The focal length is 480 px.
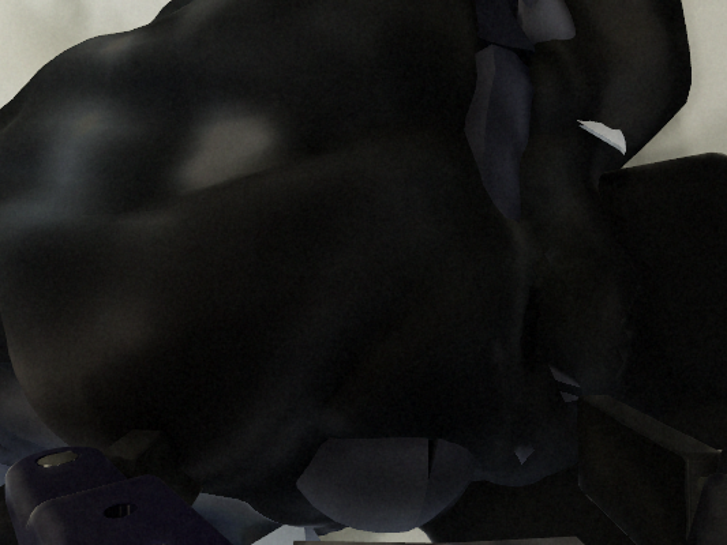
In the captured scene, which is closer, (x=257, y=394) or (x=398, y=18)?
(x=257, y=394)

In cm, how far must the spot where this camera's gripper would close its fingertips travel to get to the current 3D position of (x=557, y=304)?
5.6

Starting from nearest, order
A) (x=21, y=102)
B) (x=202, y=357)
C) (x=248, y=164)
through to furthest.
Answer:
(x=202, y=357) < (x=248, y=164) < (x=21, y=102)

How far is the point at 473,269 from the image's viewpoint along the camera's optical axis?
109mm

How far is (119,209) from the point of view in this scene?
9.4cm

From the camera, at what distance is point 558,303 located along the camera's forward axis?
13.1cm

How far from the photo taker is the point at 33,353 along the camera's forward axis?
0.088m

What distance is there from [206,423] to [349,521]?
5.9cm

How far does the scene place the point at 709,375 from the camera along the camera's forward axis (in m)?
0.130

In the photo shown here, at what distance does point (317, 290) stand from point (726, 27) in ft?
0.768

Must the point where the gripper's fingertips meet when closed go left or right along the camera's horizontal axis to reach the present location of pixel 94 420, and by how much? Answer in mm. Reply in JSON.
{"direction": "left", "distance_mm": 56}

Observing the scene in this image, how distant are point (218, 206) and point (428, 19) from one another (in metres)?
0.070

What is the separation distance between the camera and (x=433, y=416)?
0.349 ft

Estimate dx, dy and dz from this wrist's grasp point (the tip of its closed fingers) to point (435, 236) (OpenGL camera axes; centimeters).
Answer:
(1.0, 4.8, 1.6)

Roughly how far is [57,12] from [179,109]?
0.261 meters

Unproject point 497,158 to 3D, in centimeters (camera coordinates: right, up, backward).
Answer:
(3.5, 3.0, -12.6)

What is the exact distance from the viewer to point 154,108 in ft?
0.362

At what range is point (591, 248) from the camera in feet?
0.443

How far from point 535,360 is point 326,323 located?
71 mm

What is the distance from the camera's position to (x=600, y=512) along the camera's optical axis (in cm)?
13.8

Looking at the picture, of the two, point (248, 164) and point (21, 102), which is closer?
point (248, 164)

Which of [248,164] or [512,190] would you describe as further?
[512,190]

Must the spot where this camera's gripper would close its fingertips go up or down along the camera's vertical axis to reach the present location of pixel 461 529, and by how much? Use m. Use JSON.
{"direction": "down", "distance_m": 0.046}

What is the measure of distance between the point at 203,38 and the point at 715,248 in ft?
0.461

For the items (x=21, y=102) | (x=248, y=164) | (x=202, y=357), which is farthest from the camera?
(x=21, y=102)

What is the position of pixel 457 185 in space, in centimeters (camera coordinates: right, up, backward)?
(2.2, 2.0, -11.4)

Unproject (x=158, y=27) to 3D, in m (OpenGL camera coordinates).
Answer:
(-0.047, 0.057, -0.111)
